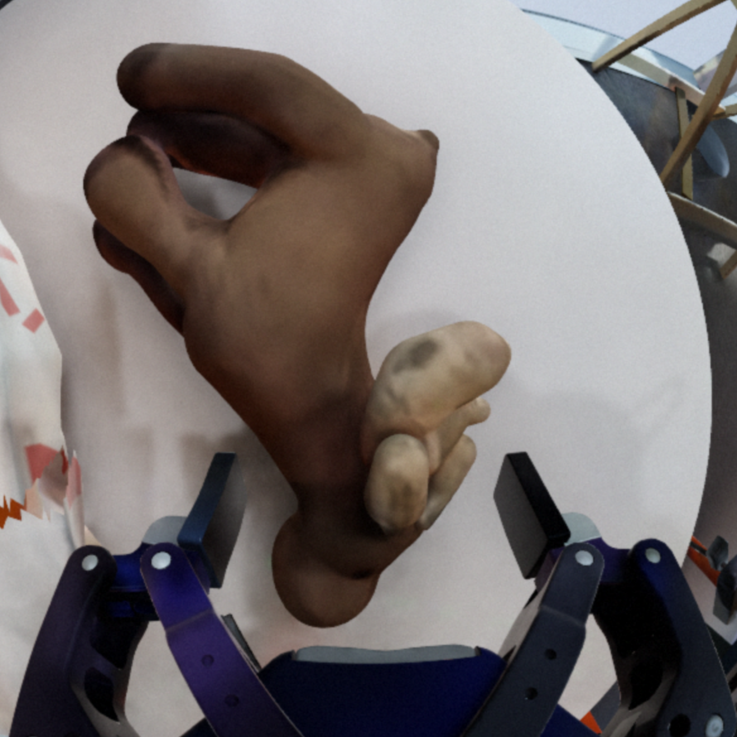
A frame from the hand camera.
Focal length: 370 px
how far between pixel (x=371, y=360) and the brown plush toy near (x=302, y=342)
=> ~5.7 cm
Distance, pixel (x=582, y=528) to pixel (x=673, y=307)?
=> ~14.4 cm
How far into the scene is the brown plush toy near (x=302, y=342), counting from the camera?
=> ~8.8 cm
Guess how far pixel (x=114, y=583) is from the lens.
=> ~6.2 cm
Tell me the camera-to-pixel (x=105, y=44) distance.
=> ~12.0 cm
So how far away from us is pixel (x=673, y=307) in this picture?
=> ~14.8 cm
